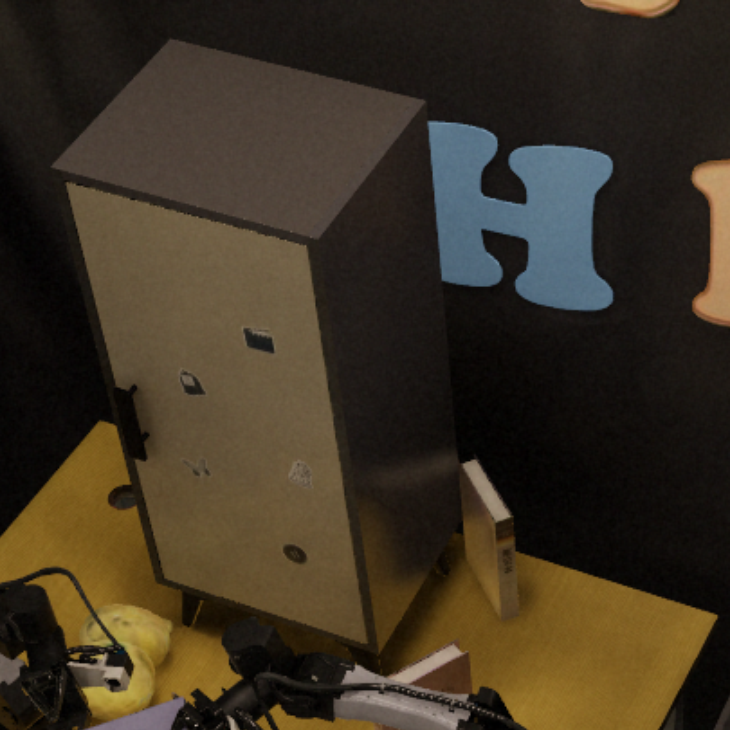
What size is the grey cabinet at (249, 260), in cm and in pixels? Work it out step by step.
Physical size ≈ 88.0 cm
Endpoints: (231, 54), (281, 623)
Apparent size = sqrt((281 - 231)^2 + (623 - 54)^2) = 571 px
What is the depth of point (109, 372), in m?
3.064
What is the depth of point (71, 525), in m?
3.668
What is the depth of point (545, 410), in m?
3.646
